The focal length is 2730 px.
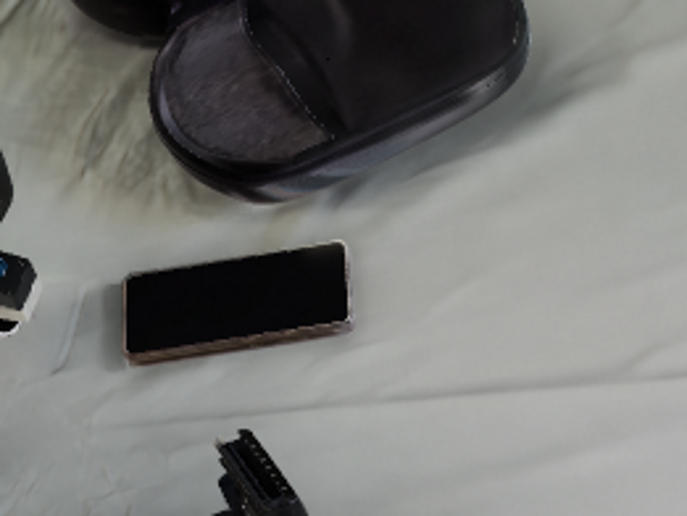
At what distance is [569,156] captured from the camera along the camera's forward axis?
79.02 inches

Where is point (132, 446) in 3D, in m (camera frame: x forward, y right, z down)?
(1.903, -0.146, 0.131)

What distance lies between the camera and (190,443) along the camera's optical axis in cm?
189.5

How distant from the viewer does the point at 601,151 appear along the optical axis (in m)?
2.005

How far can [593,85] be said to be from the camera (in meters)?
2.048

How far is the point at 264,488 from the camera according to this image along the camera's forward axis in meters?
1.730

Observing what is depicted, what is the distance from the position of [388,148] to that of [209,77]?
0.157 metres

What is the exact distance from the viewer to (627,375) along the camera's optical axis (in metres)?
1.866

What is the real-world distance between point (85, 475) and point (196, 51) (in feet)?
1.228

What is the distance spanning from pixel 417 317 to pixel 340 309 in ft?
0.178

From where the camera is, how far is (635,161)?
1.992 metres

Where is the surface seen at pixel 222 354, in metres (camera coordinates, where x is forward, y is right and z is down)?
(1.940, -0.086, 0.068)

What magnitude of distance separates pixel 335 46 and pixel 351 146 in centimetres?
11.8

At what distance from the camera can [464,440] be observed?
1855mm

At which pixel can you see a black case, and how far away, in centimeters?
[335, 64], 207.4 centimeters

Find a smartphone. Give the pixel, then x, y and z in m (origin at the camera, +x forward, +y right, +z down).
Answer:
[185,327], at (1.947, -0.112, 0.050)
